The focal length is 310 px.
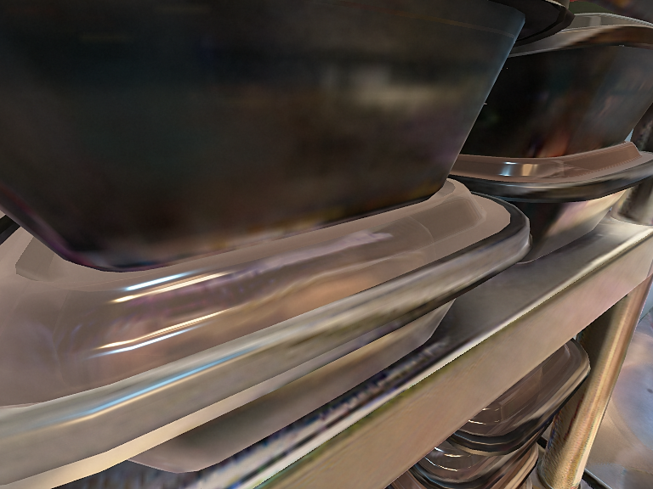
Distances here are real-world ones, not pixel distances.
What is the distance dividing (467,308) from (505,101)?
0.088 meters

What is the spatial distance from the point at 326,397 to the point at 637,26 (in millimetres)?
149

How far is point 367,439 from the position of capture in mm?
84

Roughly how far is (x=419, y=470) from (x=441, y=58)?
0.756ft

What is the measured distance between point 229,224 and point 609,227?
0.760ft

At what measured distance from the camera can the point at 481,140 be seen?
14.1 centimetres

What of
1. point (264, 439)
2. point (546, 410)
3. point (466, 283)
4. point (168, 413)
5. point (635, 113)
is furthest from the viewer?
point (546, 410)

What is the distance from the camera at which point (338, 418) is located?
8.5cm

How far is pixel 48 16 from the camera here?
0.110 ft

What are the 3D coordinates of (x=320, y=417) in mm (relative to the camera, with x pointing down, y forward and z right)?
(48, 87, -1)

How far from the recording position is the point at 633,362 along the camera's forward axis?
40.4 centimetres

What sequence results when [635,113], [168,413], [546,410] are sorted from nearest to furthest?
[168,413], [635,113], [546,410]

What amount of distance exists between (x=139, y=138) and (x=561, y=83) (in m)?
0.136

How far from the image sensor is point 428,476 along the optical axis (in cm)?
18.8

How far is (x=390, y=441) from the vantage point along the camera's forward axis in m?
0.090

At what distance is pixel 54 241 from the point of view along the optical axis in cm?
5.3

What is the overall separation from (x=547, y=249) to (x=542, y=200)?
48mm

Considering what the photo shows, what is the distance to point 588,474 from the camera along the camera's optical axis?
0.962 feet

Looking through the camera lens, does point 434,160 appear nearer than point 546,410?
Yes

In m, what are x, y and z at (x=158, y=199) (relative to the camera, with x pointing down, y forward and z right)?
(-0.007, 0.049, -0.024)

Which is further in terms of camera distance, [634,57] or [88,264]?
[634,57]

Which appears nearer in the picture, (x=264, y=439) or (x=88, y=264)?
(x=88, y=264)

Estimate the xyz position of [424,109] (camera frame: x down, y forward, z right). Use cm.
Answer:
(-2.8, 6.1, 2.1)
